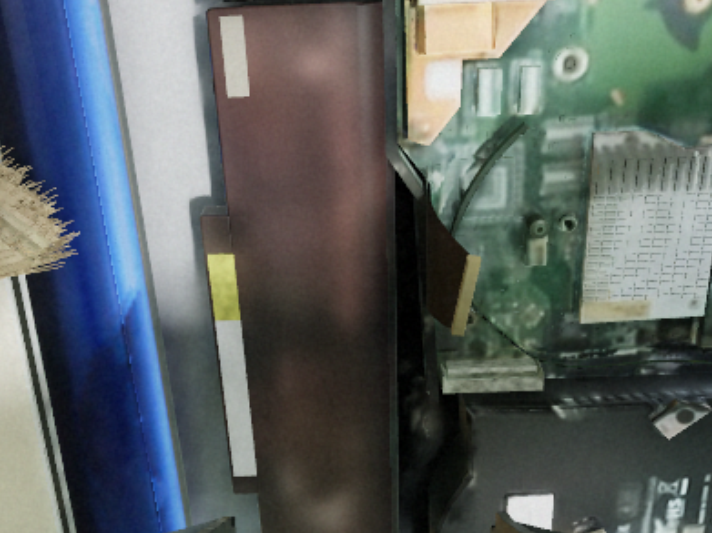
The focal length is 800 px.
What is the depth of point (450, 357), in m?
0.245
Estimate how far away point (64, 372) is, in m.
0.227
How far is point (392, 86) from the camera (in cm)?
20.1
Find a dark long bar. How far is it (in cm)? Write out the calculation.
Position in the image: (323, 181)
Edge pixels: (209, 295), (396, 292)
Apparent size = sqrt((396 - 209)**2 + (295 - 292)**2) = 187 px
True size ~ 5.2 cm
Depth = focal length * true size / apparent size = 800 * 5.2 / 187 = 22.2 cm
